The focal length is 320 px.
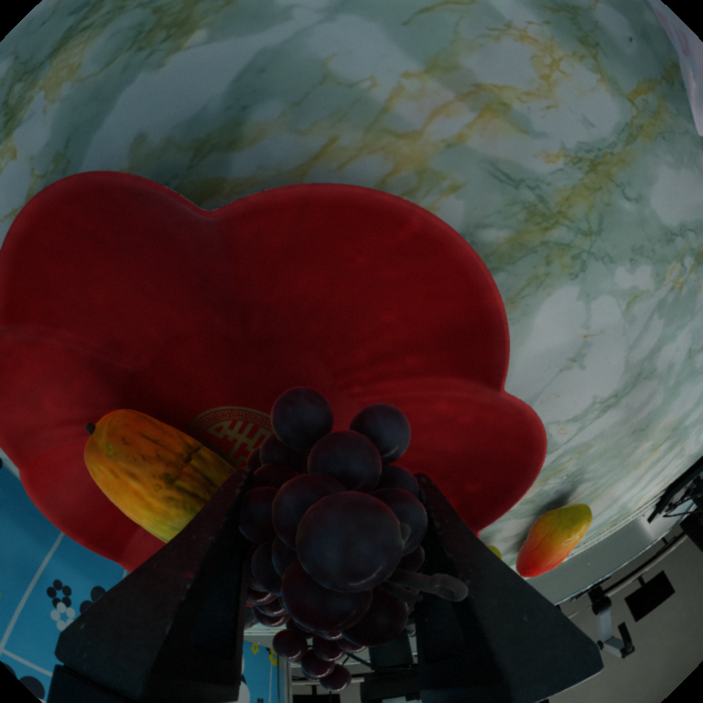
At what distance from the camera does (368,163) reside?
98 mm

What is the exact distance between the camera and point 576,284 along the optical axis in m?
0.13

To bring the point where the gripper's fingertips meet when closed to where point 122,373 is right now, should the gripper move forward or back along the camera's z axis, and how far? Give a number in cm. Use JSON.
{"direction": "forward", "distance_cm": 2.2}

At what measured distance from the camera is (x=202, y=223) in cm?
6.4

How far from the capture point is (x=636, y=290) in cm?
13.1

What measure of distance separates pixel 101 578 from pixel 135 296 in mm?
437

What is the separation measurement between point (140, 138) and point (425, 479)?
153mm

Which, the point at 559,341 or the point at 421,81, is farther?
the point at 559,341

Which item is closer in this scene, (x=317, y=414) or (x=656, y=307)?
(x=317, y=414)

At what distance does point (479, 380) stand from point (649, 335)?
168 millimetres

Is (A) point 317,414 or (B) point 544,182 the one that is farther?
(B) point 544,182

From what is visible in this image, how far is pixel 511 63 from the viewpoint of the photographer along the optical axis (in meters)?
0.08

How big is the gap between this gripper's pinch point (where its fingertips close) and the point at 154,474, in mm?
68

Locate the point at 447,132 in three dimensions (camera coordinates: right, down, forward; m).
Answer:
(0.034, -0.078, 0.093)

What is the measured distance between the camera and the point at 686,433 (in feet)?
0.77

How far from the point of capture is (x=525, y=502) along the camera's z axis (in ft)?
0.72

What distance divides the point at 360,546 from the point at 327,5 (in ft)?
0.49

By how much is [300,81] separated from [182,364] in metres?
0.12

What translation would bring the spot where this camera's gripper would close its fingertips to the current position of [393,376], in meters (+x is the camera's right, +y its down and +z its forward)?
(0.022, -0.033, 0.021)

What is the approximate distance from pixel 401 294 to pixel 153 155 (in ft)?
0.33

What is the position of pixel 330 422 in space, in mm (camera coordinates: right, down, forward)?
(-6, 19, 86)

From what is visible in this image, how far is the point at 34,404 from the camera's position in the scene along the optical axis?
9.7 cm

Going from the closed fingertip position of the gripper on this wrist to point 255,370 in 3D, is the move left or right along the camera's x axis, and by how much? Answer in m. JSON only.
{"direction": "left", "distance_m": 0.032}

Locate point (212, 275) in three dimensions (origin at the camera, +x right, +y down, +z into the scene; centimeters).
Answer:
(-4.2, -2.3, 9.1)

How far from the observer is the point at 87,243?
0.07m
